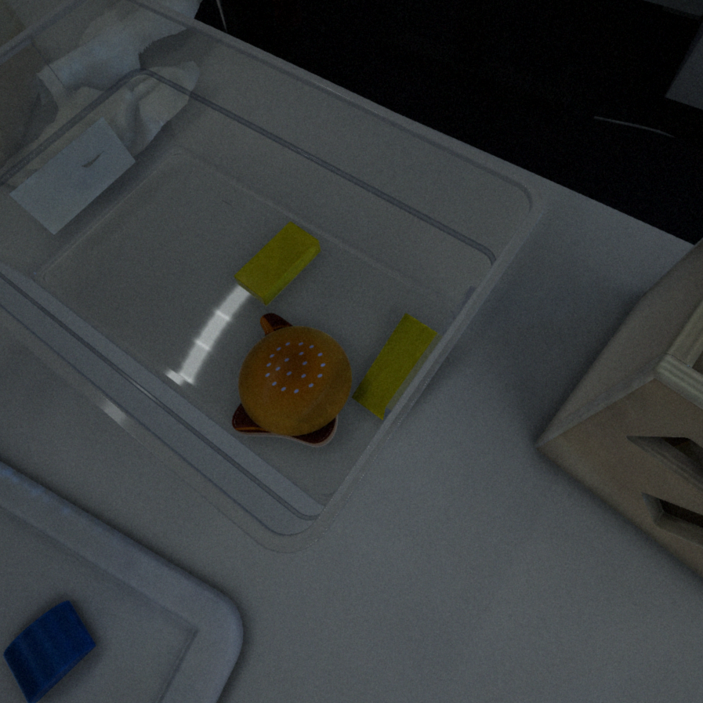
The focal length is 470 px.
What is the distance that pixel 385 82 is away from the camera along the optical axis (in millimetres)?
1454

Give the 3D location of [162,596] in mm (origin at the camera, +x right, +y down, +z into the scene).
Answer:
(-103, 134, 265)

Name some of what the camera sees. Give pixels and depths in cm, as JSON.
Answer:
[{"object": "brown toy", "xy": [243, 419], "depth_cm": 29.3}, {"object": "blue block", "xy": [45, 647], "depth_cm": 25.2}, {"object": "yellow block", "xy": [292, 257], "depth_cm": 33.2}]

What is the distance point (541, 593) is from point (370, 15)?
184.8 centimetres

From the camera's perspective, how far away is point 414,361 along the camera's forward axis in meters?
0.293

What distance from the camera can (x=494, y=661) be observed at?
0.831 feet

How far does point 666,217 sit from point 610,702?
1.300 metres

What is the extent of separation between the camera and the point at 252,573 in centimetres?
27.7

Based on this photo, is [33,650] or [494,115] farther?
[494,115]

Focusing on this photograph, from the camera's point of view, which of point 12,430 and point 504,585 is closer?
point 504,585

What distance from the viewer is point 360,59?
150.0 centimetres

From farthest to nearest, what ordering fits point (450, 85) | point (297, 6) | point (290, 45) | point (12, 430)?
point (450, 85) > point (290, 45) > point (297, 6) > point (12, 430)

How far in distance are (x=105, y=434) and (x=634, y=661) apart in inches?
13.04

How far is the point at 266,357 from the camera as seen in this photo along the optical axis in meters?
0.289

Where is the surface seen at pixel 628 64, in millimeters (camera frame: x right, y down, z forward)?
(862, -894, 1415)

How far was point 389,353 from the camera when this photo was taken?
0.298 m

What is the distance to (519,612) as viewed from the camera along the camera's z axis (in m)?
0.260

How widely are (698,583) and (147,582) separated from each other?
0.990ft
